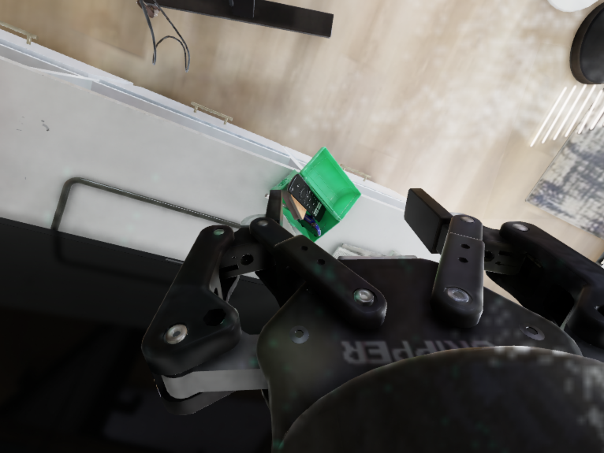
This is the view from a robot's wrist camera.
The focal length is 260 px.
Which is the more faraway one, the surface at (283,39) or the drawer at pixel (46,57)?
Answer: Farther: the surface at (283,39)
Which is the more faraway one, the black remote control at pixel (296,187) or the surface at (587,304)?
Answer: Farther: the black remote control at pixel (296,187)
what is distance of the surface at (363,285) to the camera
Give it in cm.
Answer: Looks like 7.8 centimetres.
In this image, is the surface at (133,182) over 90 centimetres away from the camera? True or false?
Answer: False
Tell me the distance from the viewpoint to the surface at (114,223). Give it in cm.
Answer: Somewhere near 51.8 centimetres.
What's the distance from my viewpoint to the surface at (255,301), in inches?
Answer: About 21.2 inches from the camera.
